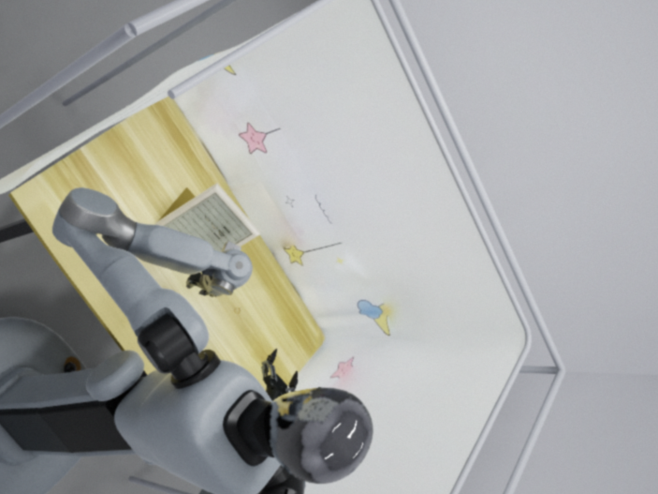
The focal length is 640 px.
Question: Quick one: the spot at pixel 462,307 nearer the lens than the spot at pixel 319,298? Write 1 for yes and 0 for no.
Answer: 1

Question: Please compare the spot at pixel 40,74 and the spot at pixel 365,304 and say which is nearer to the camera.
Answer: The nearer one is the spot at pixel 365,304.

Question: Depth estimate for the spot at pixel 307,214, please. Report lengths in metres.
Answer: Maybe 1.96 m.

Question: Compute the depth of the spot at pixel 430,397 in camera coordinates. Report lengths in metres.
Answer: 1.73 m or so.

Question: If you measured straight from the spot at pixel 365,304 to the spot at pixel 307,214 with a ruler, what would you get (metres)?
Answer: About 0.36 m apart.

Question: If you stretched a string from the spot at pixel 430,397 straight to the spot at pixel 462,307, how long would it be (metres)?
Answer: I get 0.27 m.

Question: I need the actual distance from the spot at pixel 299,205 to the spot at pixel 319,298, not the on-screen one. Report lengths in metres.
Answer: Around 0.34 m.

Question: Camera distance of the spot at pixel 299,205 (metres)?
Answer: Approximately 1.96 m.

